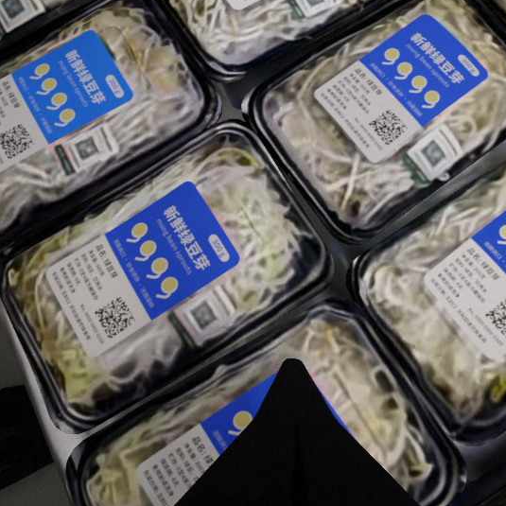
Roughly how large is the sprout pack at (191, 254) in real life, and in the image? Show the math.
Real size ≈ 18.4 cm
Opposite edges: (24, 352), (294, 194)
Apparent size = sqrt((294 - 24)^2 + (352 - 194)^2) = 313 px
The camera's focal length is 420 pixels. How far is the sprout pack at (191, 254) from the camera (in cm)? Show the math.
Depth = focal length * real size / apparent size = 420 * 18.4 / 313 = 24.7 cm
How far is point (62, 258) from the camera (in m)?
0.242
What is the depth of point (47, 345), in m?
0.237
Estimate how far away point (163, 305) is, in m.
0.234
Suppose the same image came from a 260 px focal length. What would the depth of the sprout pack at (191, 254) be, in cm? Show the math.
Depth = focal length * real size / apparent size = 260 * 18.4 / 313 = 15.3 cm
